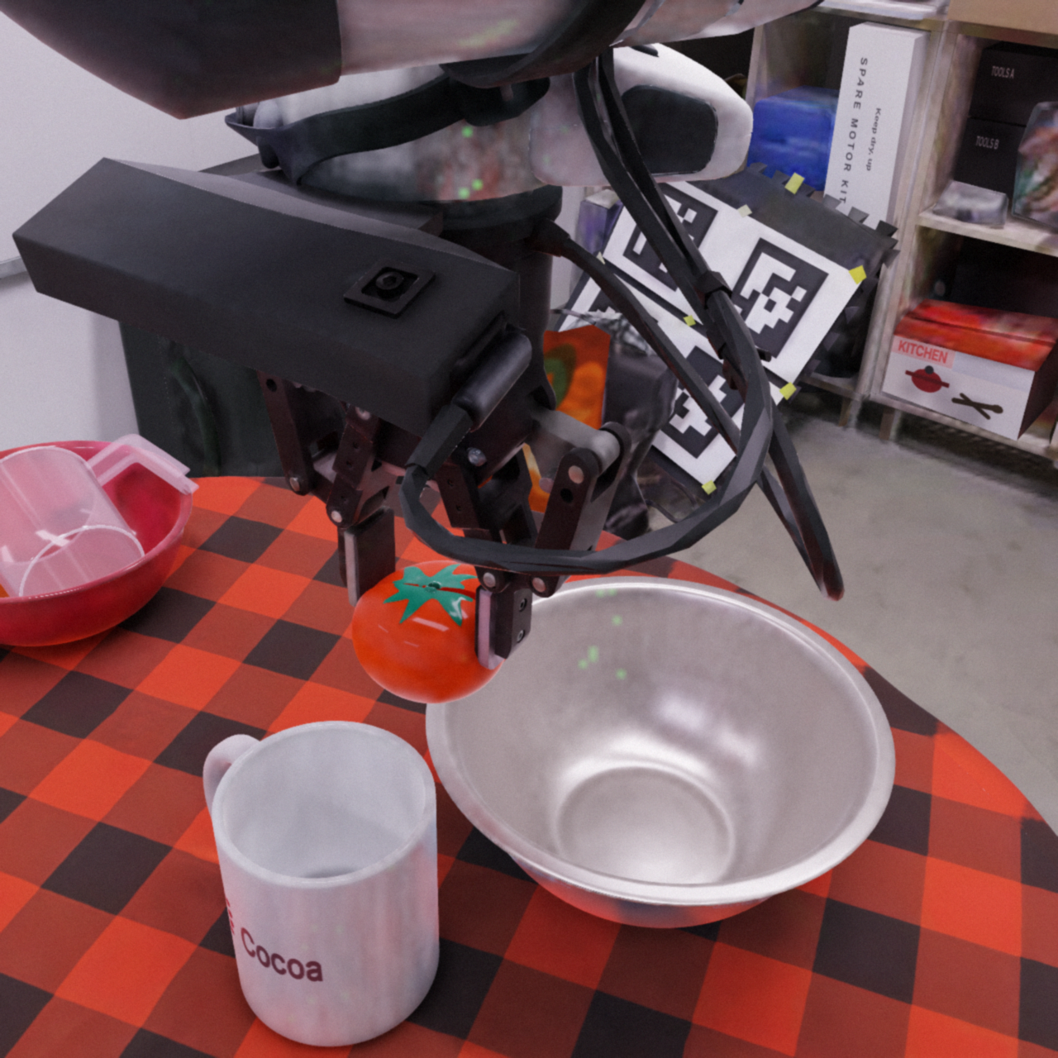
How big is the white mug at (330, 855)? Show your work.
Physical span ≈ 12.3 cm
Endpoints: (309, 723), (360, 1042)
Span in pixels = √((360 − 309)² + (1042 − 723)²) = 323 px
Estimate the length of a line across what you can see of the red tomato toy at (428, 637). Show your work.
Physical span ≈ 4.2 cm
Endpoints: (422, 702), (433, 587)
Span in pixels = √((433 − 422)² + (702 − 587)²) = 116 px
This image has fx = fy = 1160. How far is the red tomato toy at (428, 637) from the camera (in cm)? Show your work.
Distance from the camera = focal length × physical span ÷ span in pixels = 1160 × 4.2 ÷ 116 = 42.0 cm
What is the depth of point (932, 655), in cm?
181.1
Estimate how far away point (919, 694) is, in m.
1.733
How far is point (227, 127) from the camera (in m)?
1.732
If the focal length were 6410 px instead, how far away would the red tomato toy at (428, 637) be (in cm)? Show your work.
Distance from the camera = focal length × physical span ÷ span in pixels = 6410 × 4.2 ÷ 116 = 232.1 cm
